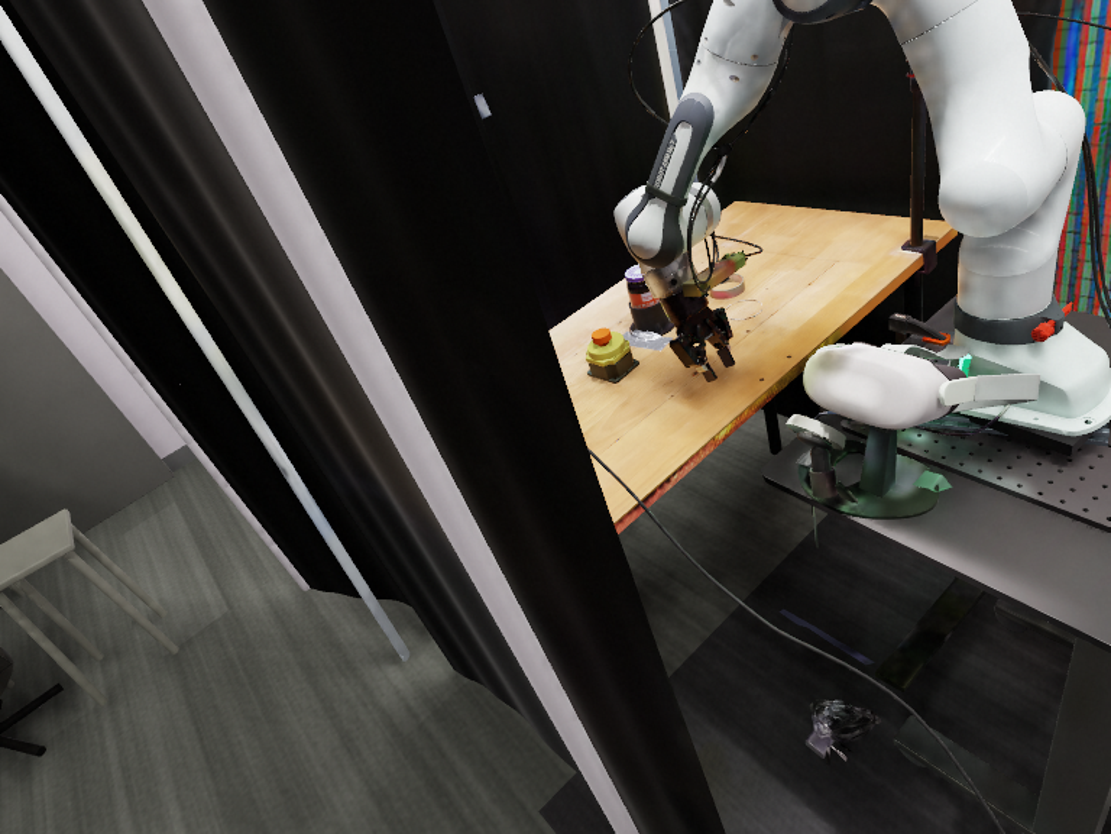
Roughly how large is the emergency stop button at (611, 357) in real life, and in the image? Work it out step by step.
Real size ≈ 10.9 cm
Endpoints: (587, 348), (636, 366)
Size in pixels = √((636 − 587)² + (366 − 348)²) = 52 px
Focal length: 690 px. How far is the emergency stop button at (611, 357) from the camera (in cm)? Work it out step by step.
Depth = focal length × real size ÷ size in pixels = 690 × 10.9 ÷ 52 = 144.6 cm
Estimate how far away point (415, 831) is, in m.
1.68
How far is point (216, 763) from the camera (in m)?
2.02
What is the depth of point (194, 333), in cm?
146.5
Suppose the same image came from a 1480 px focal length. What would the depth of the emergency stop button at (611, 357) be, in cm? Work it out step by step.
Depth = focal length × real size ÷ size in pixels = 1480 × 10.9 ÷ 52 = 310.2 cm
